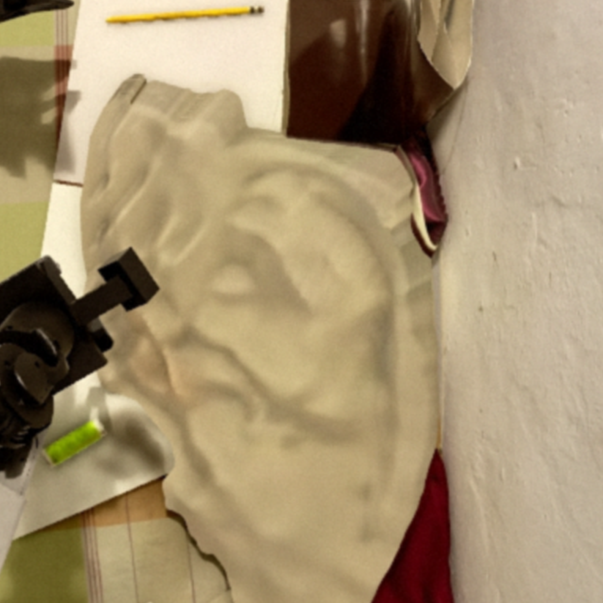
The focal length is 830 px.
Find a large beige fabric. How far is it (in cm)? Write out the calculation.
Location: (347, 413)
Endpoints: (97, 377), (438, 350)
Size in the image = sqrt((438 - 97)^2 + (377 - 350)^2) = 342 px
Real size ≈ 37.0 cm
Distance = focal length * real size / size in the image = 830 * 37.0 / 342 = 89.8 cm
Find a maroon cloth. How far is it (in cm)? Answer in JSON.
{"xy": [403, 592], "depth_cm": 90.2}
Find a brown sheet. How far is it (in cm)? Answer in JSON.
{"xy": [378, 103], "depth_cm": 95.7}
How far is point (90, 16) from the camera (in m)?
0.927
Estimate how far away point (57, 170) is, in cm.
90.5
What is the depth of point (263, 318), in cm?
91.6
